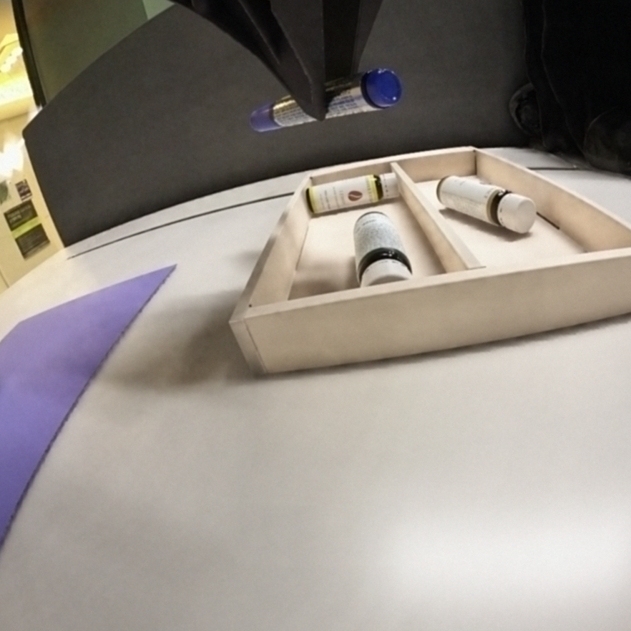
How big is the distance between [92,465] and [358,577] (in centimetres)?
11.0

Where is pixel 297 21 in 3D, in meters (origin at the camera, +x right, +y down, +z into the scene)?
(-0.007, -0.104, 0.092)

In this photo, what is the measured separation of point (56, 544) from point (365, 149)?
58.5 centimetres

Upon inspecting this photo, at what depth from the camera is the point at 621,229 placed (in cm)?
11.3

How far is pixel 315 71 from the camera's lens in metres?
0.121

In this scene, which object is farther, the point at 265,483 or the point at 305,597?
the point at 265,483

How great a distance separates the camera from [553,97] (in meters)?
0.315

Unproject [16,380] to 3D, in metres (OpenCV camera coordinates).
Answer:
(-0.225, 0.047, 0.190)

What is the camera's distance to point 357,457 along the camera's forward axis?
0.093 meters

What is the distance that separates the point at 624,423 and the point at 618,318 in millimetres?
56

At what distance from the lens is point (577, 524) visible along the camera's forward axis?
5.5 centimetres

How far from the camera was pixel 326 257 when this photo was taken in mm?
212

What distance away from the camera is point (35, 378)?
0.184 metres

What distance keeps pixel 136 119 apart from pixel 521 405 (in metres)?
0.782

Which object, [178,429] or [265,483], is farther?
[178,429]

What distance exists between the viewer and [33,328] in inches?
11.07

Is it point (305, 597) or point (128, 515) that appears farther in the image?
point (128, 515)
